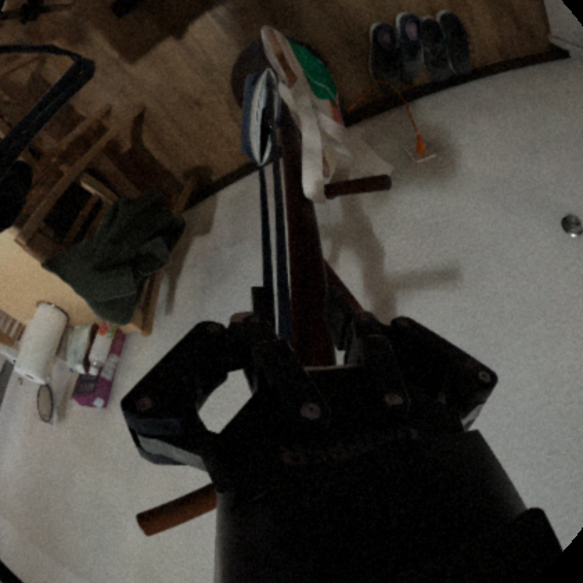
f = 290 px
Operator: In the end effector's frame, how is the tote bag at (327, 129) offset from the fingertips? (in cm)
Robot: right: 10.2, up: 14.2, forward: 29.1
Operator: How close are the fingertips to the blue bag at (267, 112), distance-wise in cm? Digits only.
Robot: 33.8
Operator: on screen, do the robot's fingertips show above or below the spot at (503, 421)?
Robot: above
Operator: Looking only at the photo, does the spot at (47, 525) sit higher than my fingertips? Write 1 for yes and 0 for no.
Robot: 0
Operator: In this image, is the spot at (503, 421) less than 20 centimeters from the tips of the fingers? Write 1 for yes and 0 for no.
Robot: 0
